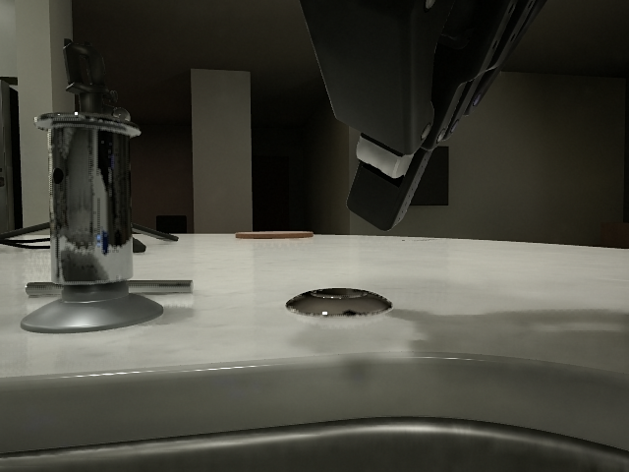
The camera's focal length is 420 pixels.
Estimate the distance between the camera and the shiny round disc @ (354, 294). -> about 18.3 cm
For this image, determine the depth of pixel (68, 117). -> about 15.2 cm
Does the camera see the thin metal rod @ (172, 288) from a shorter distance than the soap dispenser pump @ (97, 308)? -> no
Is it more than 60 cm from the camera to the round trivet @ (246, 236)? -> yes
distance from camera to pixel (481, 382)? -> about 12.0 cm
